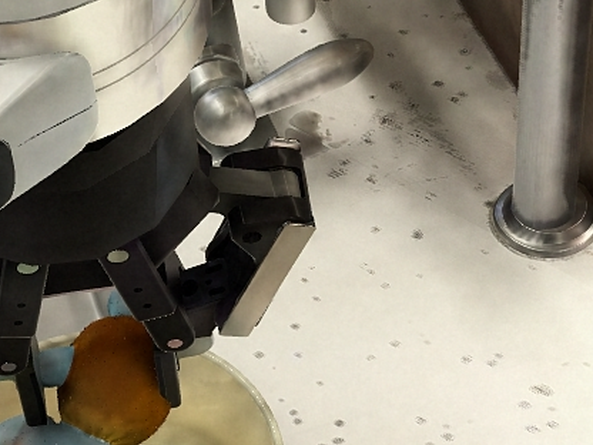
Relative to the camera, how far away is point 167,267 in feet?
1.886

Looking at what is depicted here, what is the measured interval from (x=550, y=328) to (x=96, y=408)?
219 mm

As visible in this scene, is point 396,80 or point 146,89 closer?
point 146,89

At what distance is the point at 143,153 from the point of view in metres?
0.486

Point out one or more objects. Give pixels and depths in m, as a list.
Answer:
- tap lever [307,73]: 0.780 m
- plush toy [86,371]: 0.612 m

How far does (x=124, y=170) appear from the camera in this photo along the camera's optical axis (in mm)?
487

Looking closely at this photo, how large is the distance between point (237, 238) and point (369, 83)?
316mm

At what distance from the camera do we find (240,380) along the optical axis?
67.0cm

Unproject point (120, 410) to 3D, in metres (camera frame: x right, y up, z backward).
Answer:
(-0.054, -0.058, -0.608)

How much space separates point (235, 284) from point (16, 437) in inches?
3.91

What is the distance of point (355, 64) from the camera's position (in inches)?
30.83

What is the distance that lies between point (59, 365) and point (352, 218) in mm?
214

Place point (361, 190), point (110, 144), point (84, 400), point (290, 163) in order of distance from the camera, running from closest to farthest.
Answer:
point (110, 144) → point (290, 163) → point (84, 400) → point (361, 190)

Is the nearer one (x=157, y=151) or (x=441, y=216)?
(x=157, y=151)

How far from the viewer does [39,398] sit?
1.996 ft

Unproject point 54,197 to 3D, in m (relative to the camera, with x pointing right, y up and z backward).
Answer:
(-0.059, 0.006, -0.483)

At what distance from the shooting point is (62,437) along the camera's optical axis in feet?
2.005

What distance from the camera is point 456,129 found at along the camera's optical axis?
2.734ft
